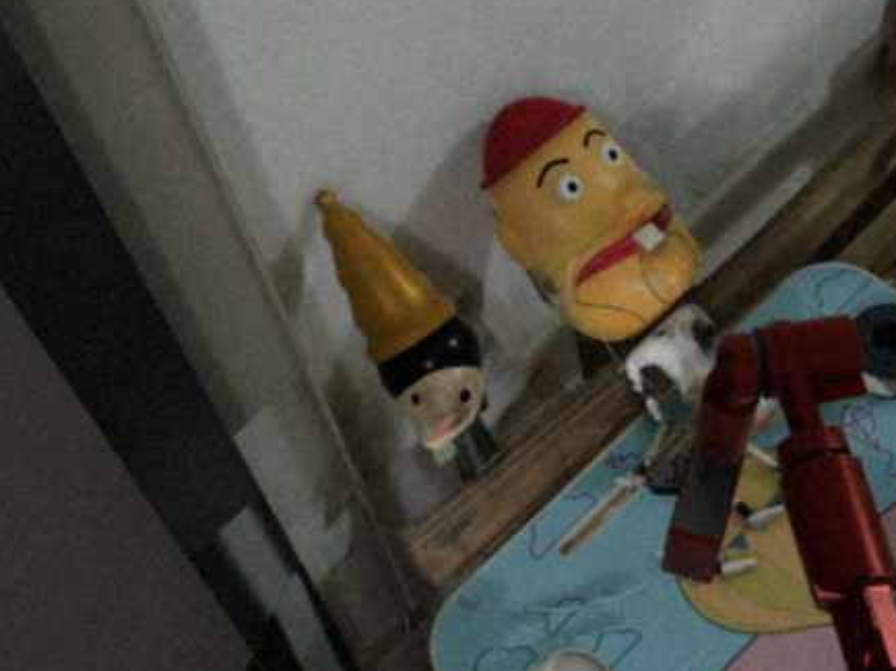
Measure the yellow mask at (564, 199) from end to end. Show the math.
Actual size ≈ 25.2 cm
Edges: (493, 118), (664, 312)
Size in the image = √((664 - 493)² + (312 - 118)²) = 259 px
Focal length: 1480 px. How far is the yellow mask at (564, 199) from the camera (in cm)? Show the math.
Depth = focal length × actual size / size in the image = 1480 × 25.2 / 259 = 144.0 cm
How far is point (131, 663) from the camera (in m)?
1.144
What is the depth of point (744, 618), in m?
1.334
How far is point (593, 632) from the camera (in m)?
1.338
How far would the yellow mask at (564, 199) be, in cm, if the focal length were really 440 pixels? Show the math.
Depth = focal length × actual size / size in the image = 440 × 25.2 / 259 = 42.8 cm
